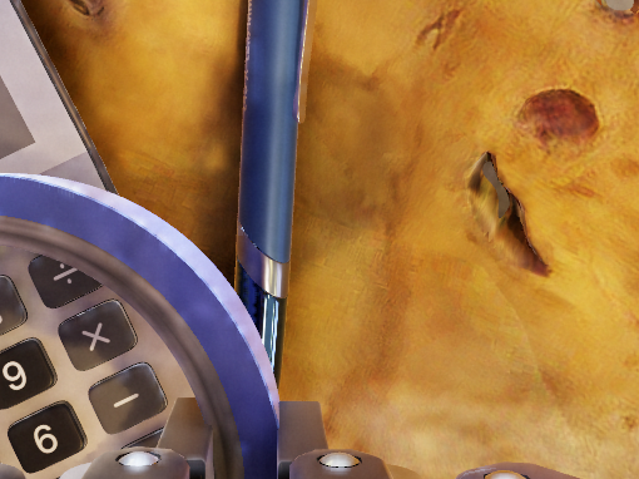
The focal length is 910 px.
How far are the gripper fingertips from the blue pen at [268, 176]? -> Around 57 millimetres.
